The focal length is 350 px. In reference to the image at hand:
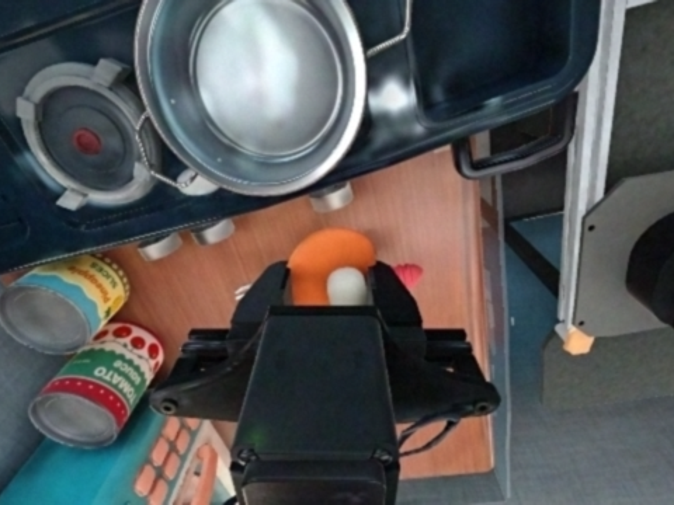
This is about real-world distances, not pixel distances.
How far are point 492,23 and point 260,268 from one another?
23.1 centimetres

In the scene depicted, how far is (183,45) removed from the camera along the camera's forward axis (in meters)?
0.167

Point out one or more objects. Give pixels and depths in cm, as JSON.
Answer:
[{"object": "tomato sauce can", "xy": [127, 348], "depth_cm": 29.9}, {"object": "silver pot", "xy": [298, 77], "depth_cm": 17.7}, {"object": "pineapple can", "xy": [59, 307], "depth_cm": 25.1}]

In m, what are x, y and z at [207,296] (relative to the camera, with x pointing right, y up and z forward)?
(-0.114, -0.039, 0.308)

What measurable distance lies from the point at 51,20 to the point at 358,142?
16.6 centimetres

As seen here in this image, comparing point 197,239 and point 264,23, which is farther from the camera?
point 197,239

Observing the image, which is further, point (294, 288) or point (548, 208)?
point (548, 208)

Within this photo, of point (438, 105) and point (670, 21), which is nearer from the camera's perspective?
point (438, 105)

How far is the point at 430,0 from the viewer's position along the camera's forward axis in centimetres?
19.4

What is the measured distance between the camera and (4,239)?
238 mm

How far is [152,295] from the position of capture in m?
0.308

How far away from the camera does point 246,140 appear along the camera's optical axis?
19.2cm

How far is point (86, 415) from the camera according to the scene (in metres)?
0.268

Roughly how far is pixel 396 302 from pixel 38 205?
0.776ft

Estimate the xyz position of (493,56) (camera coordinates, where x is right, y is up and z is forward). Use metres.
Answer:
(0.093, 0.116, 0.206)

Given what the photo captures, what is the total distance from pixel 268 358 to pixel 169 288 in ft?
0.876

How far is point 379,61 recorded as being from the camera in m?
0.180

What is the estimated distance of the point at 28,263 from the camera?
243 millimetres
